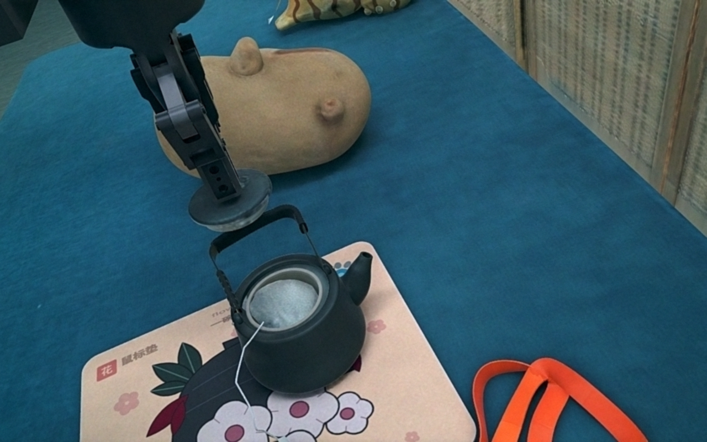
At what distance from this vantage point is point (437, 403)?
377 mm

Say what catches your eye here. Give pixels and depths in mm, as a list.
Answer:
- orange lanyard (541, 372): 367 mm
- black kettle (309, 353): 381 mm

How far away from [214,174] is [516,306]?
0.777 ft

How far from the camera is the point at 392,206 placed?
53.4cm

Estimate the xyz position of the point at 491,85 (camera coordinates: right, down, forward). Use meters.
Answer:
(0.156, -0.154, 0.644)

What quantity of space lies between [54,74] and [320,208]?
0.708 m

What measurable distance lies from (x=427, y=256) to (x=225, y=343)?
18.0 cm

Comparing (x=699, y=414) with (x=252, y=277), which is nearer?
(x=699, y=414)

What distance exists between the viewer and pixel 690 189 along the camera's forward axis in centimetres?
95.8

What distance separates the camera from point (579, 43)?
113.2 centimetres

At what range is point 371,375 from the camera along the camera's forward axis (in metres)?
0.404

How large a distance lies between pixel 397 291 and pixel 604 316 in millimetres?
152

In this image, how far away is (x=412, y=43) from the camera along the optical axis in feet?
2.503

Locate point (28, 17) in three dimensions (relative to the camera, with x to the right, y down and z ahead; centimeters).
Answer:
(-16.8, -10.5, 29.4)

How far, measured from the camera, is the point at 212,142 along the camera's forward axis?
0.332 metres

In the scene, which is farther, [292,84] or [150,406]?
[292,84]

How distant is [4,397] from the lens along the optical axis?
47.7 centimetres

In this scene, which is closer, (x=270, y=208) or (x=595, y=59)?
(x=270, y=208)
